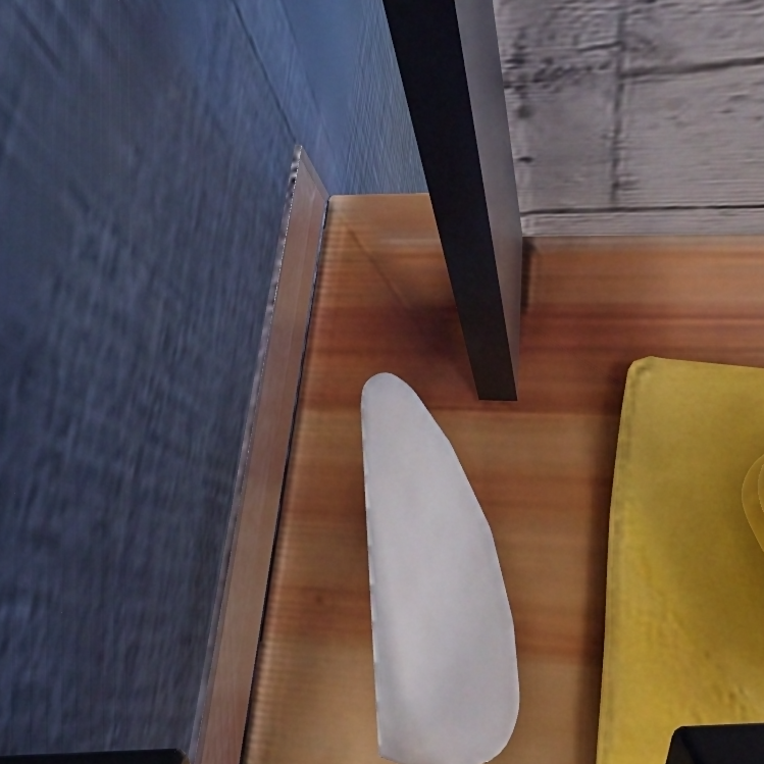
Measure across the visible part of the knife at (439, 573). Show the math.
Real size ≈ 2.5 cm
Edges: (369, 577), (500, 570)
Apparent size = √((500 - 369)² + (577 - 570)²) = 131 px
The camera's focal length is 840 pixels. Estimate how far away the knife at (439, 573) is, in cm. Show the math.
Distance from the camera = focal length · real size / apparent size = 840 · 2.5 / 131 = 16.0 cm
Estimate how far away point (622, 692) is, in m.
0.179
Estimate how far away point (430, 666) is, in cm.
15.1
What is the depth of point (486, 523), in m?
0.160
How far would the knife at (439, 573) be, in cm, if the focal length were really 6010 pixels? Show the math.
Distance from the camera = focal length · real size / apparent size = 6010 · 2.5 / 131 = 114.7 cm
